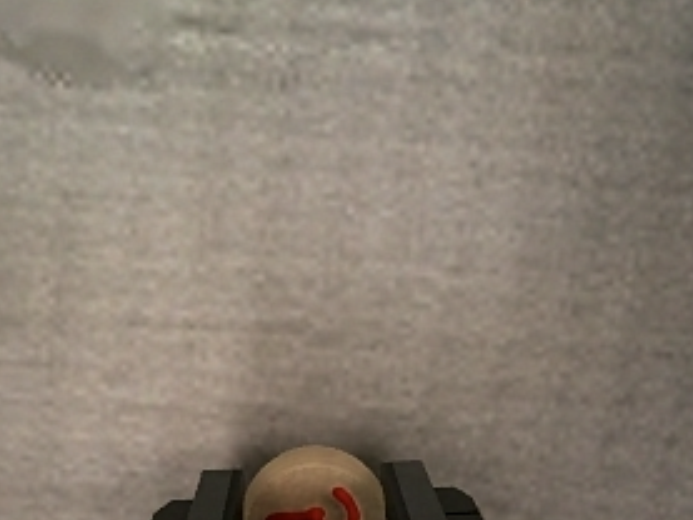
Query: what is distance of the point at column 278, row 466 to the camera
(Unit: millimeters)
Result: 148 millimeters
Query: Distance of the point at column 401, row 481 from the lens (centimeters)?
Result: 14.2 centimeters
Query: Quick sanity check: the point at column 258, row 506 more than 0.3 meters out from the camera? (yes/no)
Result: no
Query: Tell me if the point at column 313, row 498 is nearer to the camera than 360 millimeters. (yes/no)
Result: yes
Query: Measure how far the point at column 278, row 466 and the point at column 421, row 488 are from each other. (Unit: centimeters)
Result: 2.4 centimeters
